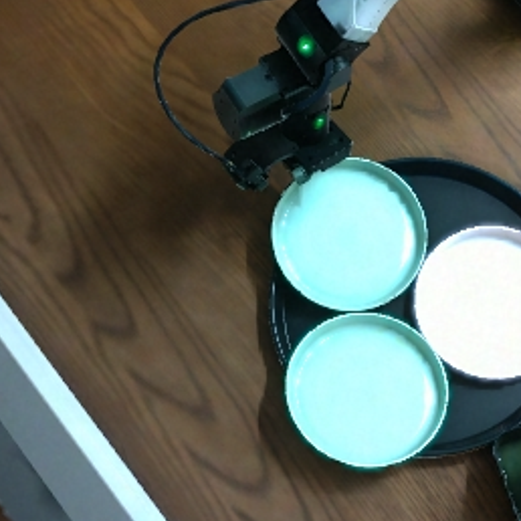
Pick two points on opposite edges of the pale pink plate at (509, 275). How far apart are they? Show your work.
Actual size ~ 18.0 cm
Opposite edges: (492, 226), (492, 377)
Apparent size = 377 - 226 = 151 px
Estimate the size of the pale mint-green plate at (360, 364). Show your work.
Actual size ~ 18.4 cm
Opposite edges: (310, 333), (423, 447)
Apparent size = sqrt((423 - 310)**2 + (447 - 333)**2) = 161 px
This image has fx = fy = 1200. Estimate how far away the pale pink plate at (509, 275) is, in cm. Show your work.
Depth = focal length * actual size / apparent size = 1200 * 18.0 / 151 = 143.0 cm
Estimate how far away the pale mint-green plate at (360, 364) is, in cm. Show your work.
Depth = focal length * actual size / apparent size = 1200 * 18.4 / 161 = 137.1 cm
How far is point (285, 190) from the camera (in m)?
1.415
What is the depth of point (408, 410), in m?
1.370
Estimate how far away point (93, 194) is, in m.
1.467
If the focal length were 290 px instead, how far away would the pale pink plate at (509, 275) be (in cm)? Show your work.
Depth = focal length * actual size / apparent size = 290 * 18.0 / 151 = 34.6 cm
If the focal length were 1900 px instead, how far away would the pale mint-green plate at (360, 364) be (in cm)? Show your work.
Depth = focal length * actual size / apparent size = 1900 * 18.4 / 161 = 217.1 cm
